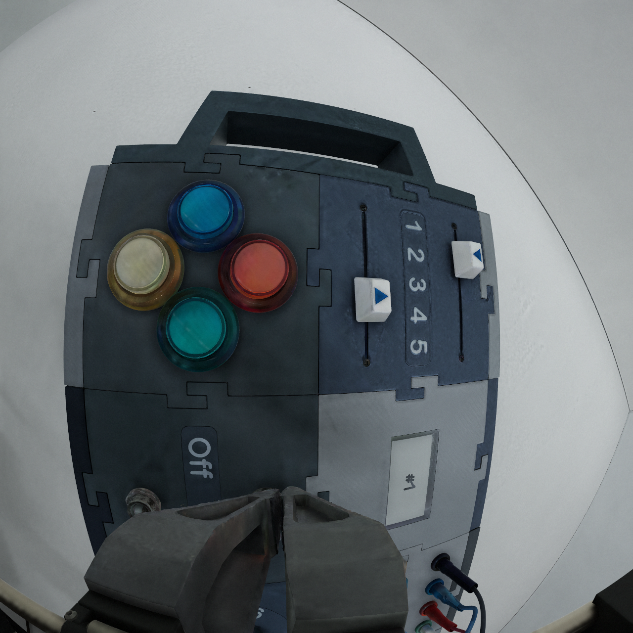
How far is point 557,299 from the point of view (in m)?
0.31

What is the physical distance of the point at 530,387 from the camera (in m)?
0.29

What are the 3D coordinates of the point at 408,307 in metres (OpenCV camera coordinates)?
(0.044, -0.004, 0.145)

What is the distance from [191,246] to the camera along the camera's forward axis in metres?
0.12

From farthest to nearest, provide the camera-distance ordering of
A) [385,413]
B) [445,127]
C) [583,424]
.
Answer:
[583,424] → [445,127] → [385,413]

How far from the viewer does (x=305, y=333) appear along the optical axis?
13.1 centimetres

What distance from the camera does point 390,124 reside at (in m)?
0.15

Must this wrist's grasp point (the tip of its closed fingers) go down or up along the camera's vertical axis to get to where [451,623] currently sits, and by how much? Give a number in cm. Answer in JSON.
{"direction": "down", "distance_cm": 11.6}

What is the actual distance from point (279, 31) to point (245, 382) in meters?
0.35

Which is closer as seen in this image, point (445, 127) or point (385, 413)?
point (385, 413)

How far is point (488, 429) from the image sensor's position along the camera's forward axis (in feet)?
0.52

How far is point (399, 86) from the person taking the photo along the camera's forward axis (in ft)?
0.89

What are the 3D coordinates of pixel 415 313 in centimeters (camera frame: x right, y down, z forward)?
(4.7, -0.1, 14.6)

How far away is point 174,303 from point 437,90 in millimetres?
372

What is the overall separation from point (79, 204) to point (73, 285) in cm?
12.7

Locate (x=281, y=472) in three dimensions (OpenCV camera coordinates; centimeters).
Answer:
(-1.5, 6.6, 12.3)

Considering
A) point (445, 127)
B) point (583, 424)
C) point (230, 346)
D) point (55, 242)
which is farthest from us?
point (583, 424)

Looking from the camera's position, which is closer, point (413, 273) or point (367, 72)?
point (413, 273)

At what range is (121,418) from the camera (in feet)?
0.35

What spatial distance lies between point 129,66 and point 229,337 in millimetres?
291

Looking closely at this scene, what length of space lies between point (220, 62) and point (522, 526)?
0.62 m

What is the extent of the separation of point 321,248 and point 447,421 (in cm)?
10.8

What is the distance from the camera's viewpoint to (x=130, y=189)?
0.11 m

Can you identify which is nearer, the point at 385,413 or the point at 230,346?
the point at 230,346

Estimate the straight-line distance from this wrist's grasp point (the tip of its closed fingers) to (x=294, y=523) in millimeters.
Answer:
56

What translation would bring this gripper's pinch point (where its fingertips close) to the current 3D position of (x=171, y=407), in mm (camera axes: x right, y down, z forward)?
(-45, -37, 11)

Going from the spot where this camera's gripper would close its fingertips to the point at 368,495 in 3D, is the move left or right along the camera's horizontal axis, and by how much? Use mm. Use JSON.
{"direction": "right", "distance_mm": 37}
